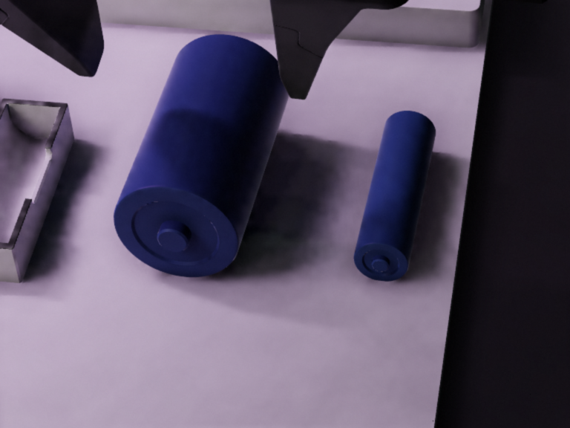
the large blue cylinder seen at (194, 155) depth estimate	17 in
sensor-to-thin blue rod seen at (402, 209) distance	17 in
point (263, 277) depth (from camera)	17 in
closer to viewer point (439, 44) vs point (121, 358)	point (121, 358)
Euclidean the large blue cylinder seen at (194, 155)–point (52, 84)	3 in
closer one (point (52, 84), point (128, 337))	point (128, 337)
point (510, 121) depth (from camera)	19 in
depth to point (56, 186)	18 in
